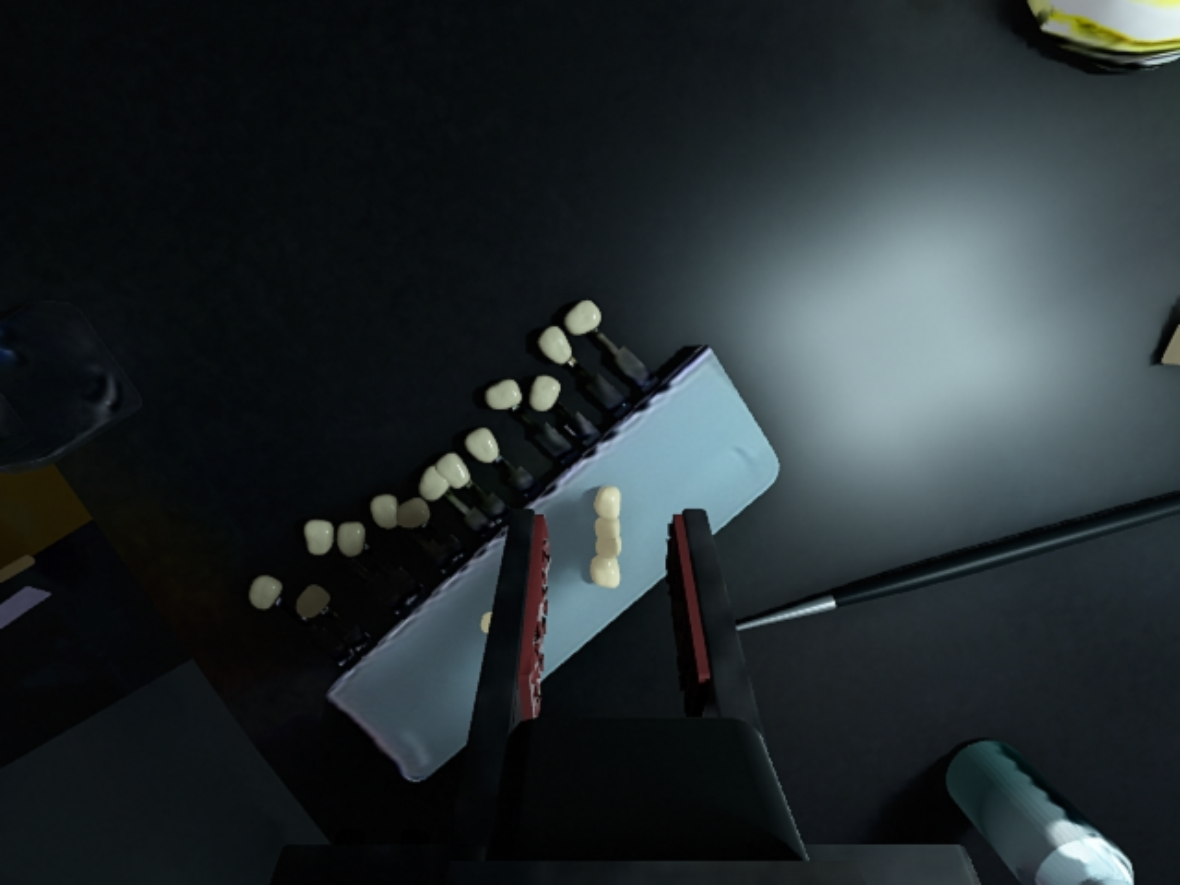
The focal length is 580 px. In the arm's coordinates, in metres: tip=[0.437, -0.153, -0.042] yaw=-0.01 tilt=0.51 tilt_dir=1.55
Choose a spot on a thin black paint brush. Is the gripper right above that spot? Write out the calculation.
Thin black paint brush: pixel (1162, 507)
Going straight down, the gripper lands at: (604, 508)
Offset right in the image ≈ 0.162 m
Offset up in the image ≈ -0.002 m
Image right, in the arm's axes = (cos(yaw), sin(yaw)) = (cos(-0.01), sin(-0.01)) = (1.000, -0.010)
Image up, in the arm's axes = (-sin(yaw), cos(yaw)) = (0.010, 1.000)
Move = offset right × image right + offset up × image up = 0.162 × (1.000, -0.010) + (-0.002) × (0.010, 1.000) = (0.162, -0.004) m
Target = tip + move = (0.437, -0.153) + (0.162, -0.004) = (0.599, -0.157) m
Length of the move = √(0.162² + (-0.004)²) = 0.162 m
Lined up (within 0.02 m)? 0.162 ≥ 0.02, so no
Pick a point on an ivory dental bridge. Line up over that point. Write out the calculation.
Ivory dental bridge: pixel (601, 568)
Going straight down, the gripper lands at: (604, 508)
Offset right in the image ≈ -0.001 m
Offset up in the image ≈ -0.017 m
Image right, in the arm's axes = (cos(yaw), sin(yaw)) = (cos(-0.01), sin(-0.01)) = (1.000, -0.010)
Image up, in the arm's axes = (-sin(yaw), cos(yaw)) = (0.010, 1.000)
Move = offset right × image right + offset up × image up = -0.001 × (1.000, -0.010) + (-0.017) × (0.010, 1.000) = (-0.001, -0.017) m
Target = tip + move = (0.437, -0.153) + (-0.001, -0.017) = (0.436, -0.170) m
Length of the move = √((-0.001)² + (-0.017)²) = 0.017 m
Lined up before the move (within 0.02 m)? 0.017 < 0.02, so yes
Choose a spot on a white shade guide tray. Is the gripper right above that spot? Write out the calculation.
White shade guide tray: pixel (723, 465)
Going straight down, the gripper lands at: (604, 508)
Offset right in the image ≈ 0.034 m
Offset up in the image ≈ 0.010 m
Image right, in the arm's axes = (cos(yaw), sin(yaw)) = (cos(-0.01), sin(-0.01)) = (1.000, -0.010)
Image up, in the arm's axes = (-sin(yaw), cos(yaw)) = (0.010, 1.000)
Move = offset right × image right + offset up × image up = 0.034 × (1.000, -0.010) + 0.010 × (0.010, 1.000) = (0.034, 0.010) m
Target = tip + move = (0.437, -0.153) + (0.034, 0.010) = (0.471, -0.143) m
Length of the move = √(0.034² + 0.010²) = 0.035 m
Lined up (within 0.02 m)? 0.035 ≥ 0.02, so no
